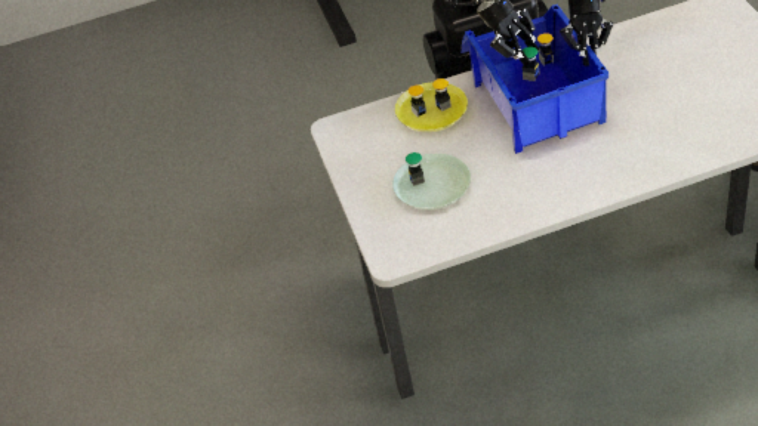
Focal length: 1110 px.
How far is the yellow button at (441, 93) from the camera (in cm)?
301.8
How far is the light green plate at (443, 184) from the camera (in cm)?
267.5
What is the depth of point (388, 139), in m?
2.811
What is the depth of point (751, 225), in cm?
339.5
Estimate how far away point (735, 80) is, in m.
2.774
